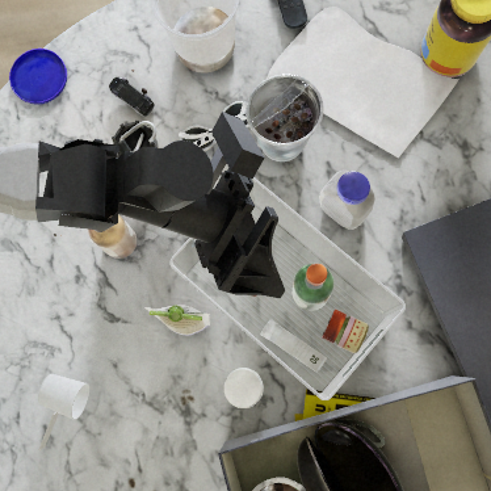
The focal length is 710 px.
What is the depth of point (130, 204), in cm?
66.4
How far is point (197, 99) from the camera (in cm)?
104.8
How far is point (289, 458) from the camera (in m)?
0.932
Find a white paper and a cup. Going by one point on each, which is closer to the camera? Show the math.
White paper: at (351, 57), depth ≈ 104.2 cm
Cup: at (277, 88), depth ≈ 91.5 cm
Comparison: 91.5 < 104.2
Answer: cup
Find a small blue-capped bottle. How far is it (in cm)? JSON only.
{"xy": [349, 219], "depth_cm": 92.5}
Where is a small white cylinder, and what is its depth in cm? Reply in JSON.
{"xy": [72, 399], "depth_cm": 92.7}
